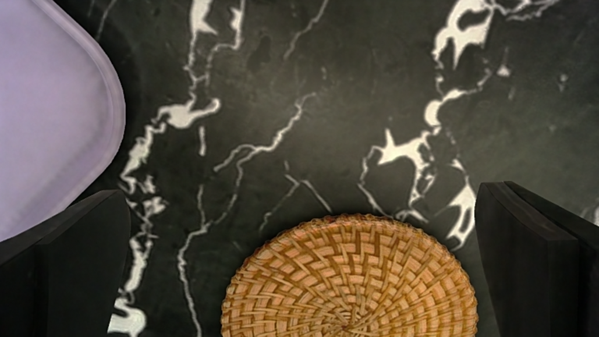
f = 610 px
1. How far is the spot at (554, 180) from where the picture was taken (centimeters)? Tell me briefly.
The spot at (554, 180) has a depth from the camera of 23.9cm.
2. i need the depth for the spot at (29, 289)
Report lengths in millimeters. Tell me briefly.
The distance from the camera to the spot at (29, 289) is 109mm.
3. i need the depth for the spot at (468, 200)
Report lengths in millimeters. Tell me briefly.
In camera coordinates, the spot at (468, 200) has a depth of 242mm.
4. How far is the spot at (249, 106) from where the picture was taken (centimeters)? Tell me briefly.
The estimated depth of the spot at (249, 106) from the camera is 22.5cm.
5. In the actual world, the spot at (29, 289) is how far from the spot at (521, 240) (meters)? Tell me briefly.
The distance from the spot at (29, 289) to the spot at (521, 240) is 0.092m.
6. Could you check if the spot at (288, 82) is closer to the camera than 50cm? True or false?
True.
